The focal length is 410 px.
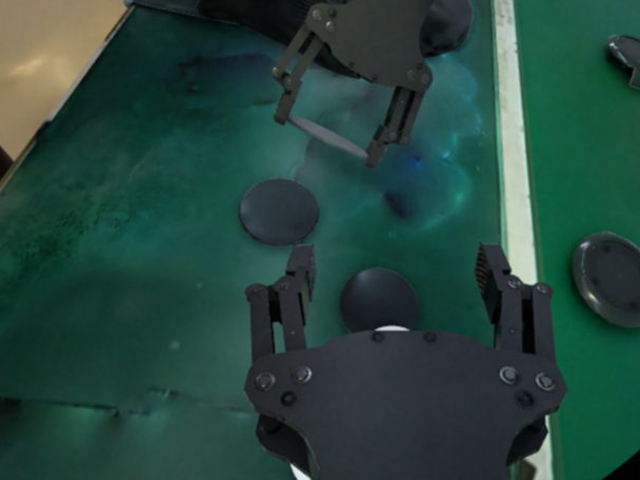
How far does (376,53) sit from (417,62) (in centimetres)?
2.8

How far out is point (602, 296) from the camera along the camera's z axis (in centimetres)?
32.6

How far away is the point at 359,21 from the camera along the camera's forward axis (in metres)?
0.250

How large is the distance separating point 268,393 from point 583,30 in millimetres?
669

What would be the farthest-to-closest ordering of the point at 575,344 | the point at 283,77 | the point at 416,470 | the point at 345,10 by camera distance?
the point at 575,344 → the point at 283,77 → the point at 345,10 → the point at 416,470

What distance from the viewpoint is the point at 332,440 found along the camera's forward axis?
10.6cm

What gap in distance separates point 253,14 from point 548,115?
1.142 ft

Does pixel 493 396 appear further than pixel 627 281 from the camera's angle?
No

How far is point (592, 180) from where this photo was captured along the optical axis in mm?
404

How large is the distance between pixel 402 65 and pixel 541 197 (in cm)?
22.4

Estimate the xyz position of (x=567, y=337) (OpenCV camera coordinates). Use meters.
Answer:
(0.211, 0.082, 0.324)

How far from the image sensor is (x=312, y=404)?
0.375 feet

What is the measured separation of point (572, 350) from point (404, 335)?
27.2 centimetres

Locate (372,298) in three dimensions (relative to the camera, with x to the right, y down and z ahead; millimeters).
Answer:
(44, 45, 326)

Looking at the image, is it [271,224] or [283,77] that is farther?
[271,224]

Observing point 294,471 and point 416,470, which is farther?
point 294,471

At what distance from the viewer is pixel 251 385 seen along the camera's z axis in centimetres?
12.1

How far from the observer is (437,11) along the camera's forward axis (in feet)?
1.456

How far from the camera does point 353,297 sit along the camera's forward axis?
1.066 ft

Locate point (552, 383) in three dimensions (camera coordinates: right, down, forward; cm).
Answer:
(6.6, 4.0, 11.0)

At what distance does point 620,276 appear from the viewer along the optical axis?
33.4 centimetres

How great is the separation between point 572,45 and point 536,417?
23.27 inches

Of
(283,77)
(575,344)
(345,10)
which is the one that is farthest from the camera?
(575,344)
